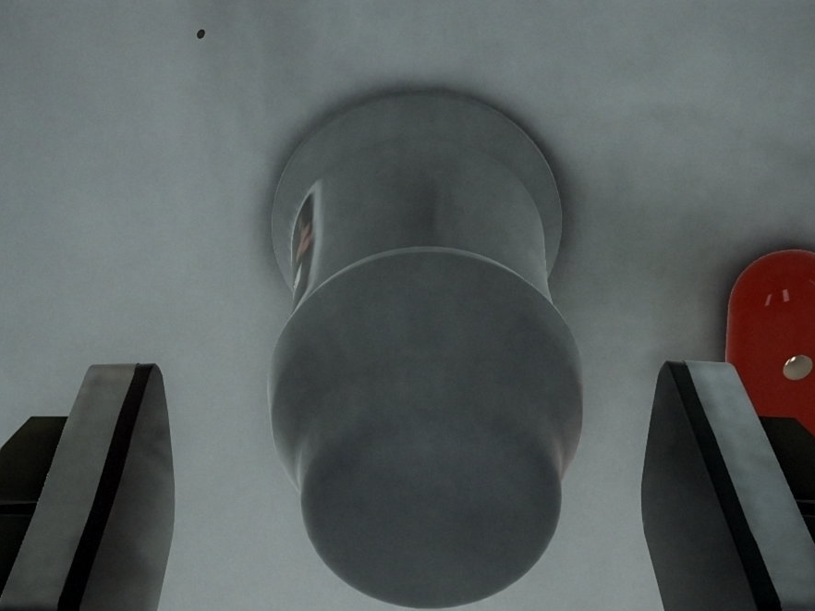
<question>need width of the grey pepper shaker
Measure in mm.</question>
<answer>35</answer>
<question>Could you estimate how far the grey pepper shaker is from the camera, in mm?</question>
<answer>127</answer>
